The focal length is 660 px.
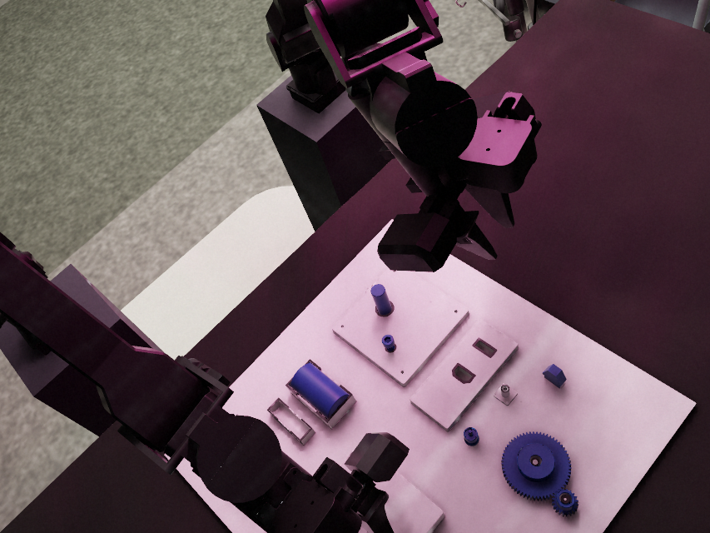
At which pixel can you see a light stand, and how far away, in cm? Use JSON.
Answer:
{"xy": [511, 25], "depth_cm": 96.4}

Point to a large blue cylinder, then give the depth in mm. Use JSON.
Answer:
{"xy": [320, 395], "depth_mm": 680}

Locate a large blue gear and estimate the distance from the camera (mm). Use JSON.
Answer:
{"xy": [554, 458], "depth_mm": 620}

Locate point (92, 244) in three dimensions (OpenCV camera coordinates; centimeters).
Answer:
(-82.3, -6.9, 204.3)

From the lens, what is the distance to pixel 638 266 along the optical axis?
72.4 centimetres

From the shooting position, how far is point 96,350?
0.49 meters

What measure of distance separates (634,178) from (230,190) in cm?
144.8

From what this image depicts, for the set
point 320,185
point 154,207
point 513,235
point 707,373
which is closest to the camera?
point 707,373

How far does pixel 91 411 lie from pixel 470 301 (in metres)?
0.54

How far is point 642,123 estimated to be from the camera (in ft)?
2.71

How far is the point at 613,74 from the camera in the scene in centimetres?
87.8

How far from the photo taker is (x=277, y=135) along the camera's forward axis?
1.04 metres

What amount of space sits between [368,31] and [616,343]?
414 mm

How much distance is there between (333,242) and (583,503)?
406 millimetres

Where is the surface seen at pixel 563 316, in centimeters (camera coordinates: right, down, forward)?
(22.1, 5.4, 71.1)

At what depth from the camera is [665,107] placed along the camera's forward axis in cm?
83.0

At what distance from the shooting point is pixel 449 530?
61.5 centimetres

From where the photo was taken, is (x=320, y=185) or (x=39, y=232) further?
(x=39, y=232)

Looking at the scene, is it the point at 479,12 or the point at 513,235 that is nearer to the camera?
the point at 513,235

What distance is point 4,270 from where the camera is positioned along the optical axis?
18.34 inches
